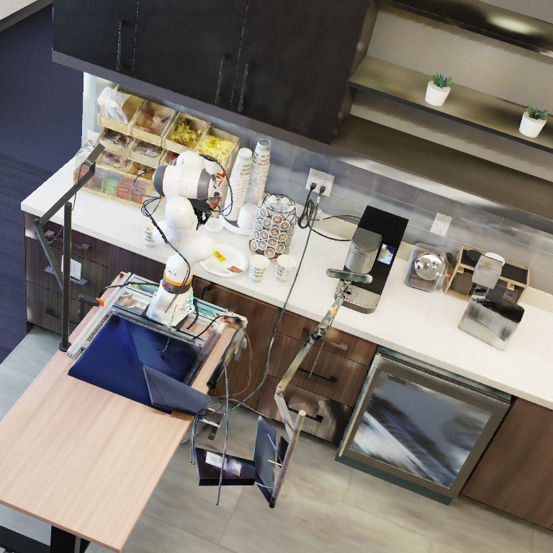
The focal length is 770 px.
**the kitchen appliance seen at 421,433 how wide**
About 0.60 metres

**In this picture, how far from the camera is the flat black box seen at 210,467?**
About 2.66 metres

**What's the camera's distance to the kitchen appliance seen at 421,433?**
About 3.52 metres

